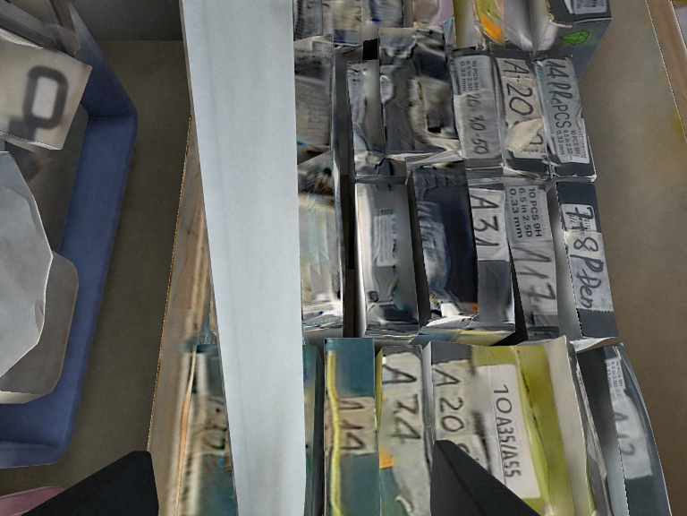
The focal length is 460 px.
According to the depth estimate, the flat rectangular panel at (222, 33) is 1.9 inches from the camera.
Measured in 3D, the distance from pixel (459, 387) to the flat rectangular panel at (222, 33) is 9.3 inches.
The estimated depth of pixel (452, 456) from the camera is 2.7 inches.
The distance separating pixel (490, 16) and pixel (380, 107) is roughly 4.5 inches.
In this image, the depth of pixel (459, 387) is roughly 9.9 inches.
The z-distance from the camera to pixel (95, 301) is 19.8 inches.
